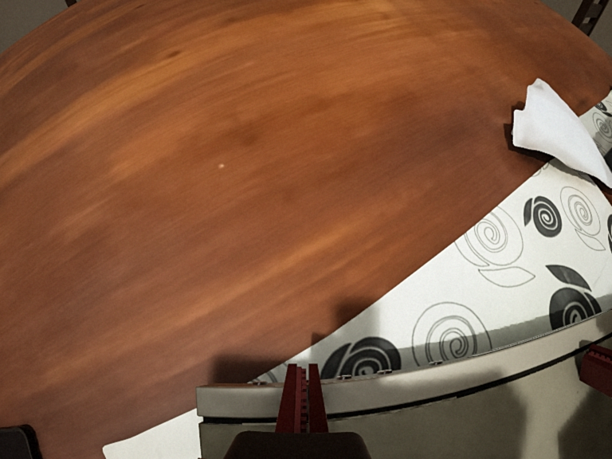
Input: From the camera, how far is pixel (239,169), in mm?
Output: 237 mm
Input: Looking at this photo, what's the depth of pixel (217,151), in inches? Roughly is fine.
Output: 10 in
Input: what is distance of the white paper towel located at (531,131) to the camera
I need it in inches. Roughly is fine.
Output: 9 in
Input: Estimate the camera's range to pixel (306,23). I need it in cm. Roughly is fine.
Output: 34 cm
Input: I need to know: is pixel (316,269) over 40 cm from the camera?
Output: no
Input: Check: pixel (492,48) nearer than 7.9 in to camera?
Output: no
